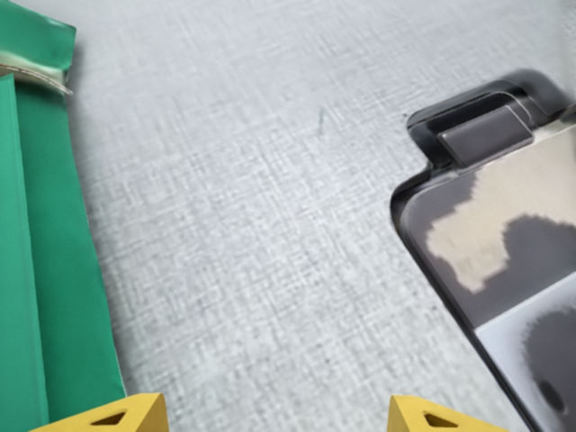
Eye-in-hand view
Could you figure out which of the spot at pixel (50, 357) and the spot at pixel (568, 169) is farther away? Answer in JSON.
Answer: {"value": "spot at pixel (568, 169)"}
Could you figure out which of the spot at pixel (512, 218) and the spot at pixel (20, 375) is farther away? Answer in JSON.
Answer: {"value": "spot at pixel (512, 218)"}
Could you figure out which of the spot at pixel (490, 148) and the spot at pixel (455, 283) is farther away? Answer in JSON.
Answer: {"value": "spot at pixel (490, 148)"}
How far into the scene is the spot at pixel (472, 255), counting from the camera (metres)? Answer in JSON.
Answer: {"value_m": 0.195}
